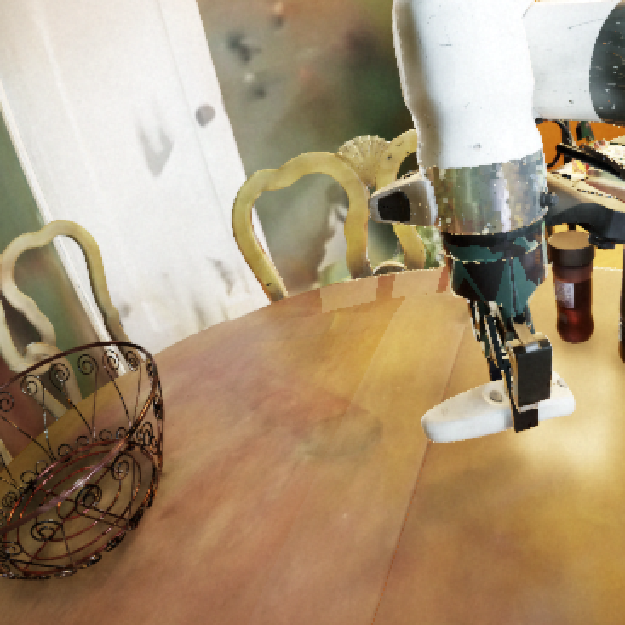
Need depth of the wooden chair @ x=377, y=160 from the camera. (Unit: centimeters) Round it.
94
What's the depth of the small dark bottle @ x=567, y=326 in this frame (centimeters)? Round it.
58
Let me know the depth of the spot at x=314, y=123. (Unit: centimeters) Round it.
221
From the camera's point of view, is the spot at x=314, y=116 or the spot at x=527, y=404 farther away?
spot at x=314, y=116
